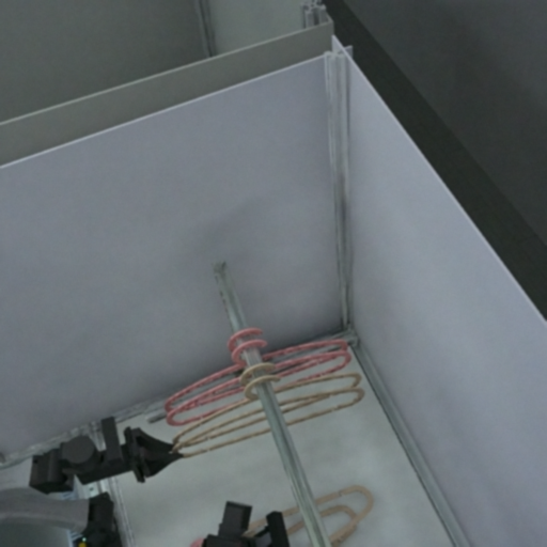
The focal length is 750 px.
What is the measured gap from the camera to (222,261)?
1.645m

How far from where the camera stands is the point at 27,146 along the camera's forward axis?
1.418 metres

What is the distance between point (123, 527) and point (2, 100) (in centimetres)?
165.2

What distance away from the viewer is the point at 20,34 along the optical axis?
2.564 meters

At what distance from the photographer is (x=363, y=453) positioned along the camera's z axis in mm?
1885

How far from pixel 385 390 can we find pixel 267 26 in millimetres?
1003

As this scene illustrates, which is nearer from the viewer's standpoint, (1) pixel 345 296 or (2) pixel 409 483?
(2) pixel 409 483

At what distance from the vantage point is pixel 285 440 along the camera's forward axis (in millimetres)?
1388

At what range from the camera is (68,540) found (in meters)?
1.818

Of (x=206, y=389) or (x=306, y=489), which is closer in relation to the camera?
(x=306, y=489)

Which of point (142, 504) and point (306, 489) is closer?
point (306, 489)

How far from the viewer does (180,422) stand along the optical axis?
163.7 centimetres

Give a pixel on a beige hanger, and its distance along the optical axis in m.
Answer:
(332,536), 1.710 m

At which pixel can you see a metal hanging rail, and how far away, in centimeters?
(309, 512), 130.4 centimeters

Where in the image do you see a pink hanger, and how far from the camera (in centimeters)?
(220, 374), 160.8 centimeters

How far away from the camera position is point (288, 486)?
72.95 inches

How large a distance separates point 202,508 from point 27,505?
42.2 cm

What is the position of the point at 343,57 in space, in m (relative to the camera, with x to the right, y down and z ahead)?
(0.128, -0.397, 1.374)

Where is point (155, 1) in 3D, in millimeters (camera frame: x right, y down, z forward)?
(-417, -960, 2646)

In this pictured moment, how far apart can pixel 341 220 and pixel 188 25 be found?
1.385 metres
